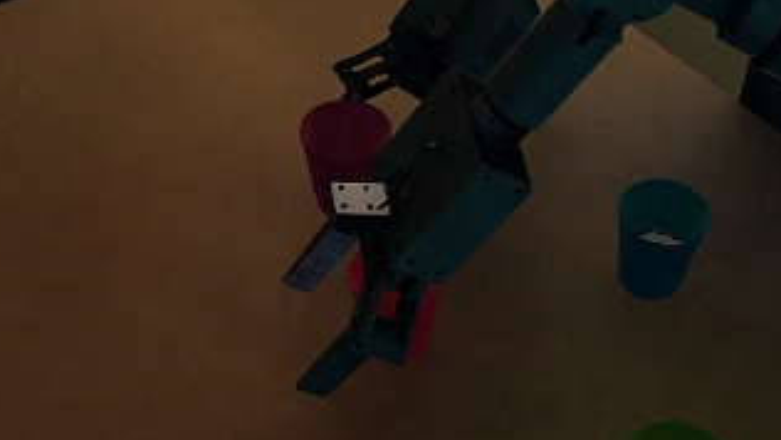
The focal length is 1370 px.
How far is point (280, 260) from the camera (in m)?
1.203
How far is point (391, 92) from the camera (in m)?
1.352
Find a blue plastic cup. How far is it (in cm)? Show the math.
Location: (671, 238)
Opposite edges: (664, 177), (664, 299)
Span in pixels = 299 − 177 = 122 px
Real span ≈ 10.3 cm
Distance = focal length × real span / span in pixels = 1370 × 10.3 / 122 = 115.7 cm
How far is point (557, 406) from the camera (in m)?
1.110
